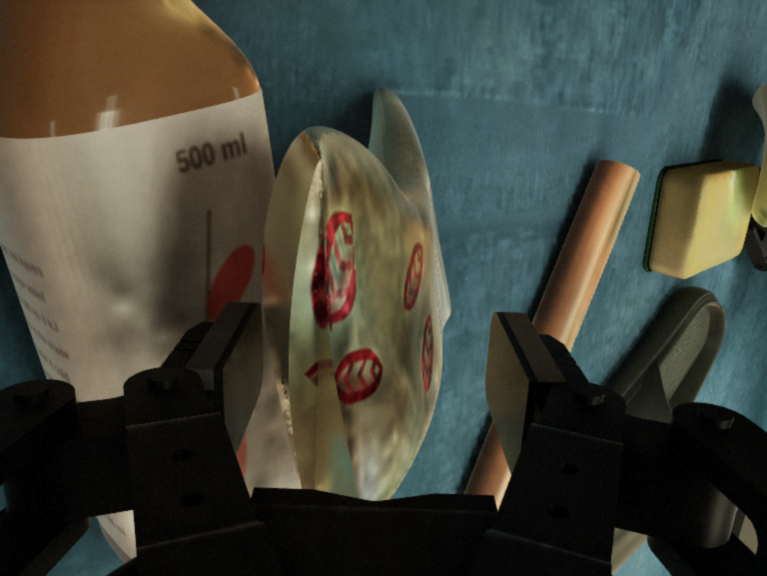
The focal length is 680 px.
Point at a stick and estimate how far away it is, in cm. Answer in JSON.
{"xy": [566, 314], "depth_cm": 36.6}
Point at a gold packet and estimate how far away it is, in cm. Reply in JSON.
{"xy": [353, 221], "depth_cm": 12.6}
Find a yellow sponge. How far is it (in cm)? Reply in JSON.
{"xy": [721, 192], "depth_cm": 45.4}
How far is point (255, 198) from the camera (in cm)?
16.1
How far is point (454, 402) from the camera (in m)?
0.353
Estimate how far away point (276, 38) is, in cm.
22.0
